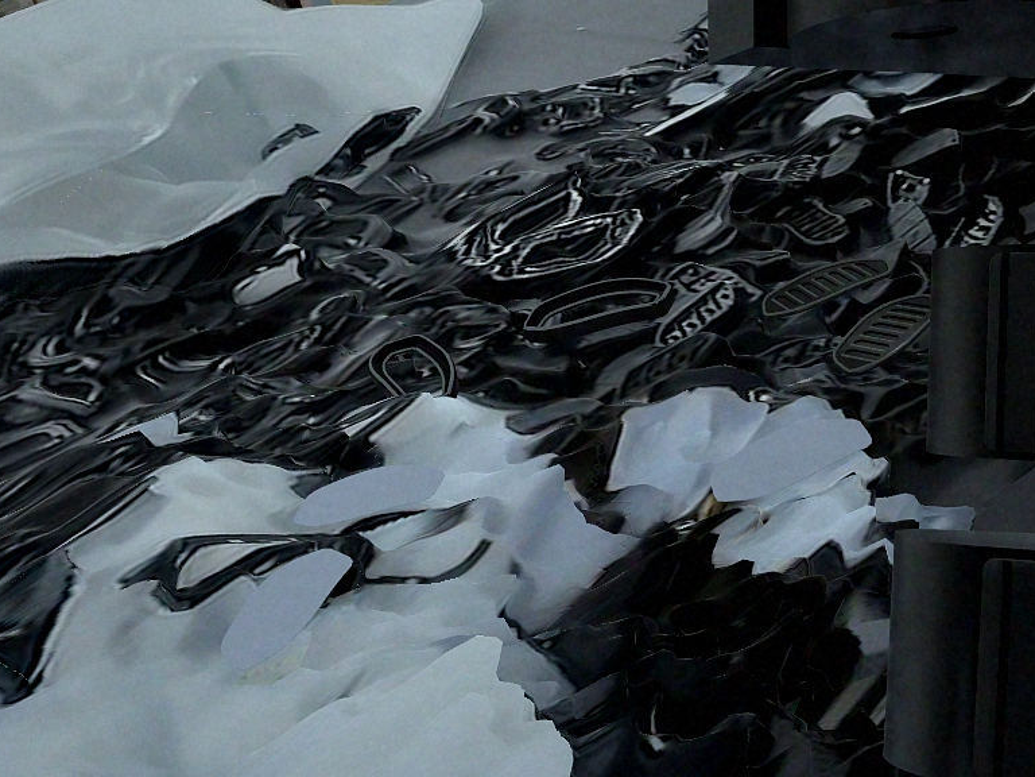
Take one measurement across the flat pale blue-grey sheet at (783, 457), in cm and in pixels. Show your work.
Actual size ≈ 5.6 cm
Edge pixels: (713, 493), (858, 420)
Size in the image = √((858 − 713)² + (493 − 420)²) = 162 px
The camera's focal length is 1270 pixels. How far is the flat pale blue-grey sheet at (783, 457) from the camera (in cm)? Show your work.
Depth = focal length × actual size ÷ size in the image = 1270 × 5.6 ÷ 162 = 43.9 cm
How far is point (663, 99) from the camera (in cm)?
79.1
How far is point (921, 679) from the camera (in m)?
0.122
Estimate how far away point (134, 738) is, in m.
0.401
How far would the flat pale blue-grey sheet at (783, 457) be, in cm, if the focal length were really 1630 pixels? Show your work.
Depth = focal length × actual size ÷ size in the image = 1630 × 5.6 ÷ 162 = 56.3 cm
